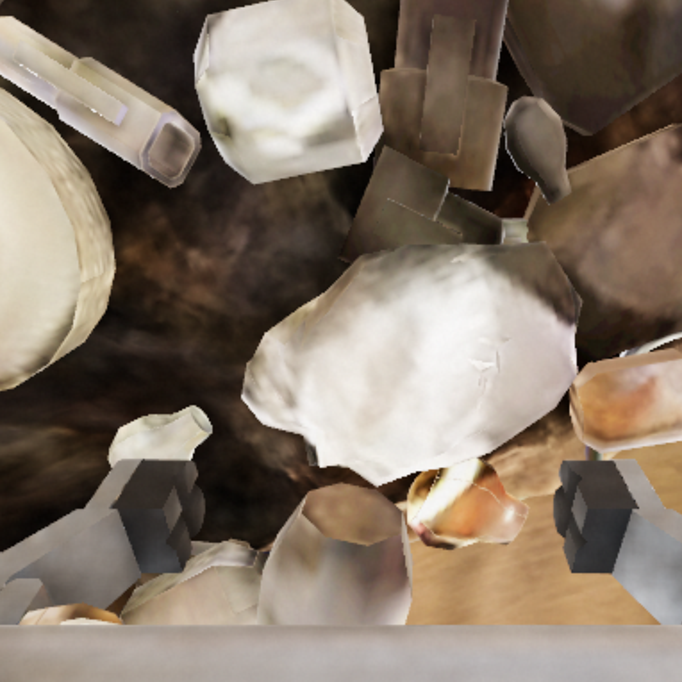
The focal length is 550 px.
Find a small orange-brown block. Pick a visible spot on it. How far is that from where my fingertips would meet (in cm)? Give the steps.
Where the fingertips would meet: pixel (378, 479), depth ≈ 12.2 cm
Small orange-brown block: pixel (609, 404), depth ≈ 19.0 cm
Ahead = object depth - fingertip depth = 19.0 - 12.2 = 6.8 cm
Right of the fingertips ≈ 7.8 cm
Down from the fingertips ≈ -1.7 cm
Distance = sqrt(ahead^2 + right^2 + down^2) = sqrt(6.8^2 + 7.8^2 + (-1.7)^2) = 10.5 cm
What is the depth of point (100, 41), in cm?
14.3
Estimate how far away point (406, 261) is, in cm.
12.2
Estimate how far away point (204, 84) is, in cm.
9.9
